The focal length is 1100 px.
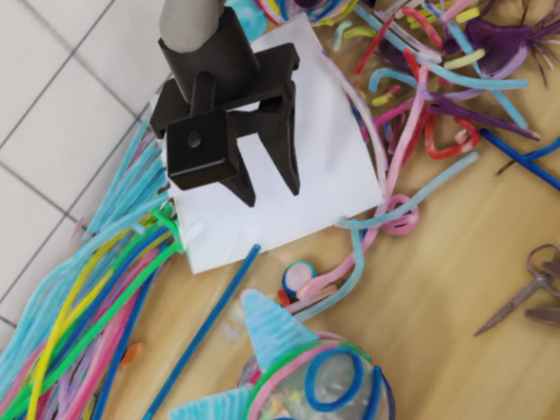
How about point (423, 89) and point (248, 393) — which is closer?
point (248, 393)

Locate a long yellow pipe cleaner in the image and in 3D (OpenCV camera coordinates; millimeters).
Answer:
(48,349), at (-184, 110, 873)

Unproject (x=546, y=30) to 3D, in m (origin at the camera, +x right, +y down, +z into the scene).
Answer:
(0.204, -0.137, 0.845)

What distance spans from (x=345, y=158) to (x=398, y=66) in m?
0.097

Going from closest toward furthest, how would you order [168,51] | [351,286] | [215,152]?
1. [215,152]
2. [168,51]
3. [351,286]

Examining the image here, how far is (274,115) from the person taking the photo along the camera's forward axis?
0.741 meters

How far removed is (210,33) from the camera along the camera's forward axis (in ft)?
2.361

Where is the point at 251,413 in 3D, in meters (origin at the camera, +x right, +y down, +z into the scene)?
(-0.018, 0.130, 0.702)

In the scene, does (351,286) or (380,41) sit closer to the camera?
(351,286)

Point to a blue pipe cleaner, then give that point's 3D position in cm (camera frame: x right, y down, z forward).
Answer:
(509, 152), at (17.1, -4.3, 82.1)

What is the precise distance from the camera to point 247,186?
818 millimetres

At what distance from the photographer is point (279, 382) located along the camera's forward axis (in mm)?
701

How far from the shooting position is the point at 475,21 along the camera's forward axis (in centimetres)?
86.4

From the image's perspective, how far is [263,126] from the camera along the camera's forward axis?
2.447 feet

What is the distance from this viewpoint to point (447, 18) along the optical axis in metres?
0.850

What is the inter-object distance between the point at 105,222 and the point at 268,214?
140 mm

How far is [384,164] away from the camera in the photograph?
0.838 m

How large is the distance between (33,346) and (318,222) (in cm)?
24.9

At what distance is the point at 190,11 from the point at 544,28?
0.301m

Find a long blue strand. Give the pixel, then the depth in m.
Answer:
[222,302], 0.853 m
